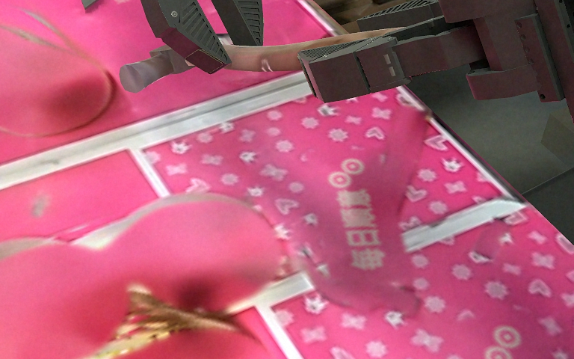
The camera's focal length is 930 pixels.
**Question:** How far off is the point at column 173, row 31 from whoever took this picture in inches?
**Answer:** Somewhere near 25.2 inches.

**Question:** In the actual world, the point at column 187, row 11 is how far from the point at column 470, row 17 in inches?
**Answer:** It comes to 10.3 inches.

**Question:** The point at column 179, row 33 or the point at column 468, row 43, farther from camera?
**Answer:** It would be the point at column 179, row 33.

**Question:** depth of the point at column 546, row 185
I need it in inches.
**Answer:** 51.7 inches or so.

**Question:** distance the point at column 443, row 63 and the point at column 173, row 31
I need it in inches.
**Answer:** Roughly 9.3 inches.

